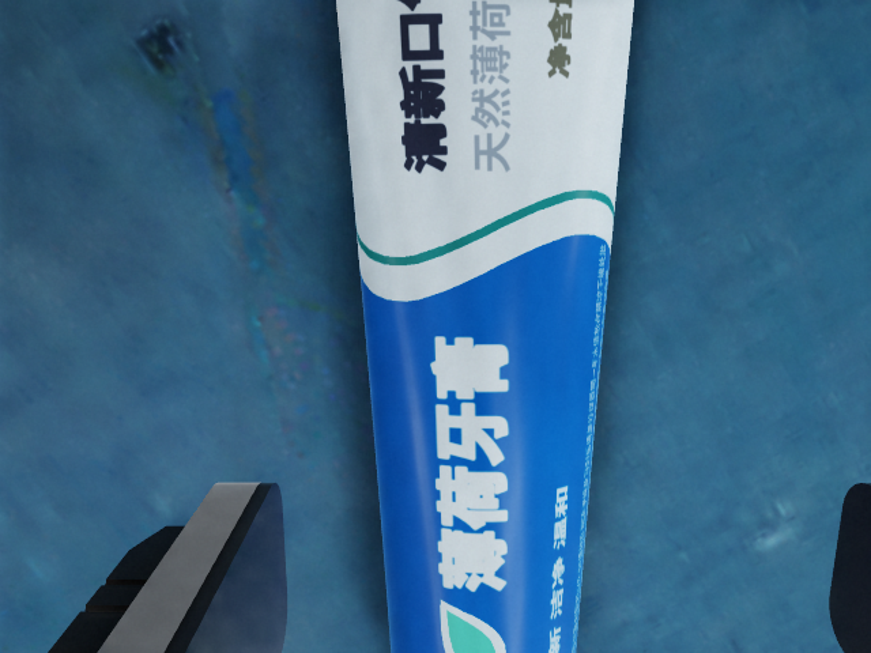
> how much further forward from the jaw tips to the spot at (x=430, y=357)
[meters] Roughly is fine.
I'd say 0.04 m.
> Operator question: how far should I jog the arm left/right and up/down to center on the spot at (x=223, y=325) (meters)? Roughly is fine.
Shift 0.06 m left and 0.01 m up.
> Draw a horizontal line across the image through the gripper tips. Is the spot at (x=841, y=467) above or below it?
In the image, the spot at (x=841, y=467) is above the gripper tips.
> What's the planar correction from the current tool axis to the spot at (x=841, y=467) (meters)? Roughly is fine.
The gripper should go 0.08 m right and 0.02 m down.
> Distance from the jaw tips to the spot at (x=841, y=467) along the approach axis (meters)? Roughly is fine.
0.07 m.
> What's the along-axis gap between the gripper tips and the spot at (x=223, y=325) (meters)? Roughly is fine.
0.07 m more.
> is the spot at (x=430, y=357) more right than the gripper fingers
no
